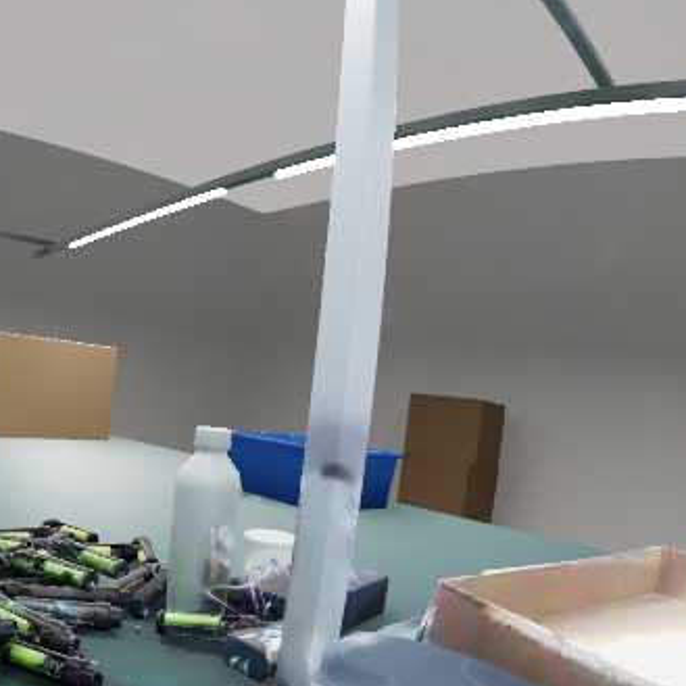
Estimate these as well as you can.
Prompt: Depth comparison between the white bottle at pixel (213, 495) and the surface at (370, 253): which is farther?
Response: the white bottle at pixel (213, 495)

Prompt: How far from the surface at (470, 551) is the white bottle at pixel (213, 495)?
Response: 0.685 metres

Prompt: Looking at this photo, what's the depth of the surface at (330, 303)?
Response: 0.436 metres

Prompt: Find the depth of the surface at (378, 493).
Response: 1.422 metres

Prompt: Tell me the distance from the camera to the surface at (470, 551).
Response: 1.047 metres

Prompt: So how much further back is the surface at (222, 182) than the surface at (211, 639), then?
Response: 1.425 metres

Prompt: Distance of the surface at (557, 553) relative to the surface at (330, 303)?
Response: 0.936 metres

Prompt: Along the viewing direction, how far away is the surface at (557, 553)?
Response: 1.118 metres

